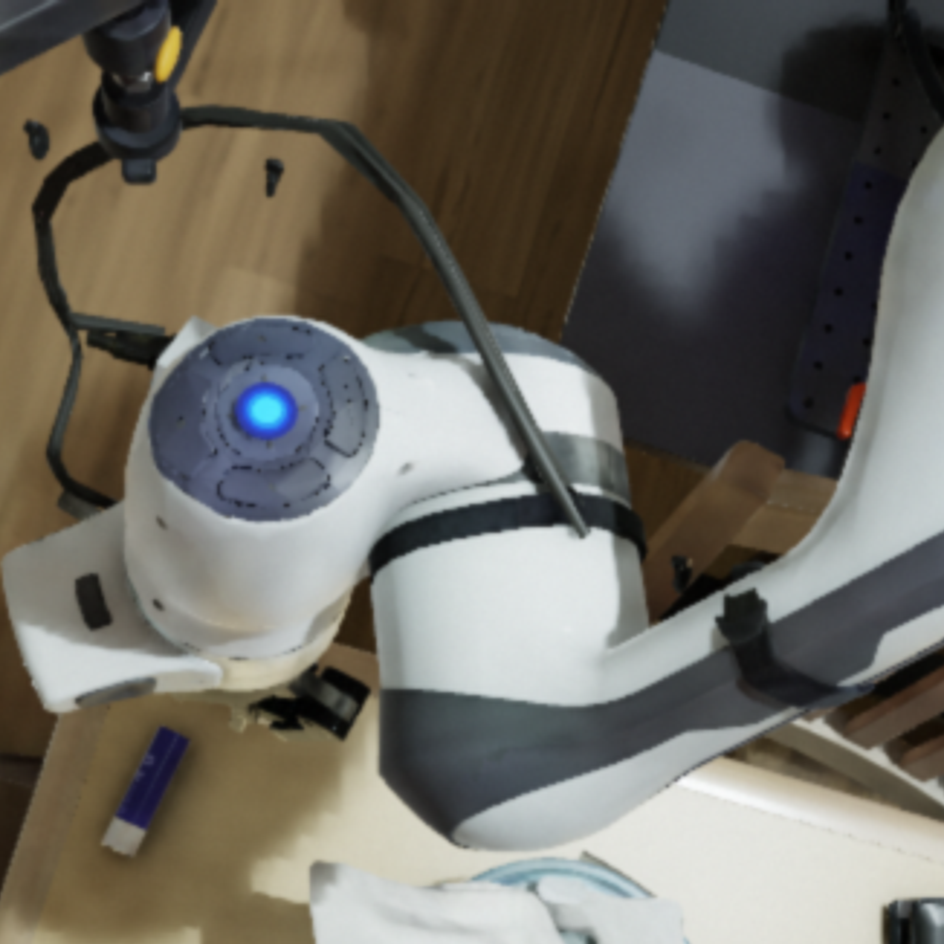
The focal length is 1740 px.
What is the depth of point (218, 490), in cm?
53.5
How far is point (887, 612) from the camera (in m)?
0.489
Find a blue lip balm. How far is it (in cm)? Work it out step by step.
Pixel: (160, 757)
Edge pixels: (116, 851), (175, 733)
Apparent size = √((175 - 116)² + (851 - 733)²) = 132 px
Physical size ≈ 6.7 cm
Depth = focal length × physical size / apparent size = 1740 × 6.7 / 132 = 88.3 cm
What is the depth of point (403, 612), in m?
0.584
